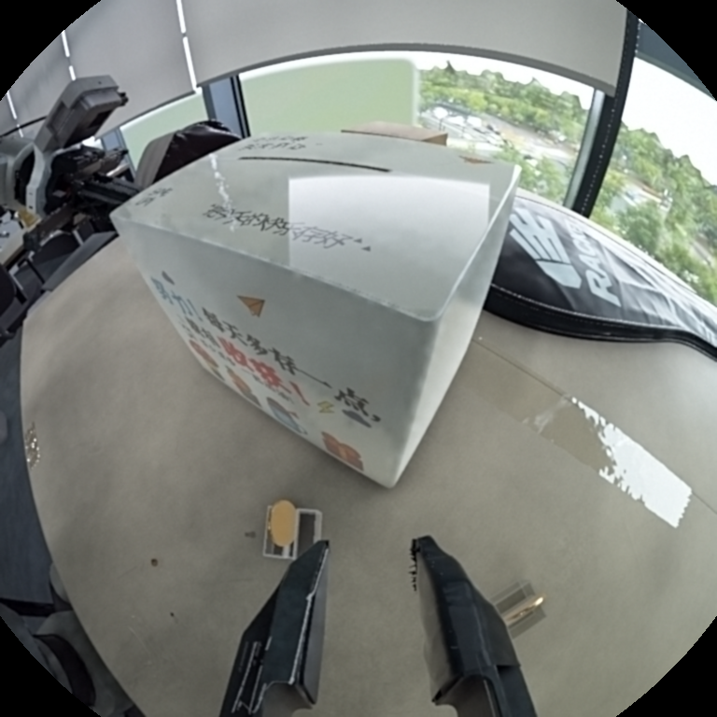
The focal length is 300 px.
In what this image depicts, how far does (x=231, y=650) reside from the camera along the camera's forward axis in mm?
106

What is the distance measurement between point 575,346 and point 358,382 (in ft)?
0.774

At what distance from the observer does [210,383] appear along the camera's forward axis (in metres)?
0.216

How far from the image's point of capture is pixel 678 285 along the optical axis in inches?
10.17

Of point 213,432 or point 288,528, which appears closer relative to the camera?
point 288,528

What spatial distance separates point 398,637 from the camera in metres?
0.114

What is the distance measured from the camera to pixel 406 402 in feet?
0.253

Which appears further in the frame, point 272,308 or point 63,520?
point 63,520

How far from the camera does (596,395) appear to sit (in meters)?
0.192

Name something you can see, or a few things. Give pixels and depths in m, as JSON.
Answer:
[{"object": "white box", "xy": [378, 265], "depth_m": 0.062}]

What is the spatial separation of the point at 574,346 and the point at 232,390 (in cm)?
28.5

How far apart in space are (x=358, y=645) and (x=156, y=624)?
0.129 m

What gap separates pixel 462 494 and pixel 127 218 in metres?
0.228

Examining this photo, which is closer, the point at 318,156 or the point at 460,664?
the point at 460,664

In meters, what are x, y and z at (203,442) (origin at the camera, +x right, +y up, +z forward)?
(-0.107, -0.058, 0.187)

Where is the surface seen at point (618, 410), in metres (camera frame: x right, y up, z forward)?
(0.212, -0.042, 0.182)

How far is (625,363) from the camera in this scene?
8.14 inches

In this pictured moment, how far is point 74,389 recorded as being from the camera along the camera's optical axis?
21.6 cm
